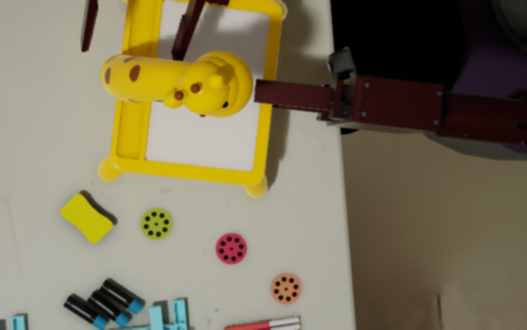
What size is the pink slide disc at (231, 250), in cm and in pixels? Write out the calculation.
True size ≈ 3.4 cm
Edges: (231, 233), (231, 264)
Size in the image = 264 - 233 = 31 px
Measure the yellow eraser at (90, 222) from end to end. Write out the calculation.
True size ≈ 5.1 cm
Edges: (68, 201), (104, 234)
Size in the image = √((104 - 68)² + (234 - 201)²) = 49 px
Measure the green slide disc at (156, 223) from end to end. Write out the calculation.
True size ≈ 3.4 cm
Edges: (156, 208), (156, 240)
Size in the image = 240 - 208 = 32 px
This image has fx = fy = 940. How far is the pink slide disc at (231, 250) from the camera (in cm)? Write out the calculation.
Distance from the camera = focal length · true size / size in the image = 940 · 3.4 / 31 = 103.1 cm
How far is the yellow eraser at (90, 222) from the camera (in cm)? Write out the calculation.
Distance from the camera = focal length · true size / size in the image = 940 · 5.1 / 49 = 97.8 cm
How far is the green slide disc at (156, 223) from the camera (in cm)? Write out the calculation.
Distance from the camera = focal length · true size / size in the image = 940 · 3.4 / 32 = 99.9 cm
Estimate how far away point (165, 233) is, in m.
1.011
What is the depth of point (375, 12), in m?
1.379
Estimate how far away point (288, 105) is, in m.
0.904
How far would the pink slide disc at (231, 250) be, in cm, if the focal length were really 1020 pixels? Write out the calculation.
Distance from the camera = focal length · true size / size in the image = 1020 · 3.4 / 31 = 111.9 cm
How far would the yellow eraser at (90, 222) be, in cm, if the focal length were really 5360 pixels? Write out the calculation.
Distance from the camera = focal length · true size / size in the image = 5360 · 5.1 / 49 = 557.9 cm
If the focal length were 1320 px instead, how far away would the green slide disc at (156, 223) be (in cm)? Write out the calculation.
Distance from the camera = focal length · true size / size in the image = 1320 · 3.4 / 32 = 140.2 cm
